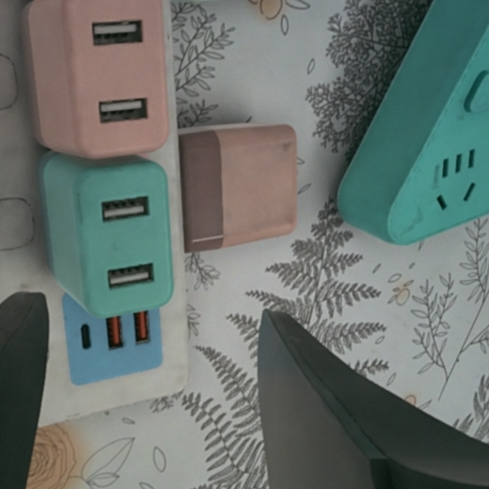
Tell me if the tool tip is pointed at the pink plug located at (75,76) with no more than 0.04 metres of miss. Answer yes or no.
Yes.

The pink plug located at (75,76): how far in front of the fingers, along the direction the hand points in m?
0.06 metres.

How far ahead along the tool axis is the teal plug located at (113,232) from the TCP in m?
0.04 metres.

find the forward offset of point (265,47) from the fingertips along the approach axis
I need it in m.
0.15 metres.

Is the teal plug located at (113,232) left or right of the robot hand?
Left.

does the tool need to go right to center on point (265,47)
Answer yes or no.
Yes.

